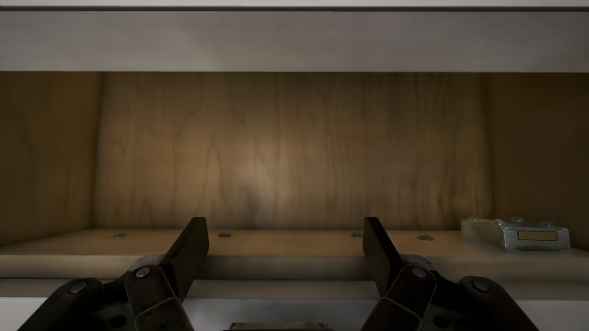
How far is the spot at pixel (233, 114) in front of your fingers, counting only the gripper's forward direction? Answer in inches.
4 inches.
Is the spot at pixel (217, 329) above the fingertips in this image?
No.
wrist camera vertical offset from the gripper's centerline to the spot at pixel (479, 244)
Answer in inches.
Down: 1 inch.
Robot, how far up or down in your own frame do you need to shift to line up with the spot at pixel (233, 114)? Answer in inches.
Up: 2 inches.
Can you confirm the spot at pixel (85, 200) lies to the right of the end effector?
No.
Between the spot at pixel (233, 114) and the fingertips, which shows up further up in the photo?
In the photo, the spot at pixel (233, 114) appears further up.
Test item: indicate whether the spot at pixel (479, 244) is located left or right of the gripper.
Right.
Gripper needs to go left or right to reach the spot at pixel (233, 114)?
Left.
